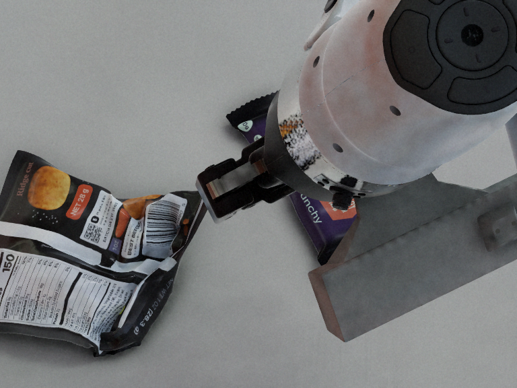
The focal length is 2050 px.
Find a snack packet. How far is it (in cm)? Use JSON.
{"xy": [110, 246], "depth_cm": 129.2}
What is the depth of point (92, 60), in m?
1.416
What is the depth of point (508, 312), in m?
1.281
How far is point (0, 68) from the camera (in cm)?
141.7
